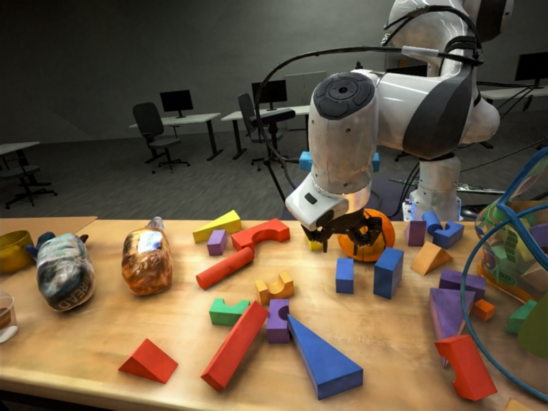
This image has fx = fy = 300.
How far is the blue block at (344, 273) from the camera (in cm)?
69.4
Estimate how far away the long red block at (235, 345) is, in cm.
51.6
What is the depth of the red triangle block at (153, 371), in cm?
52.7
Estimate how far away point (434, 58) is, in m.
0.483
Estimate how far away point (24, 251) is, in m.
0.878
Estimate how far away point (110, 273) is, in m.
0.817
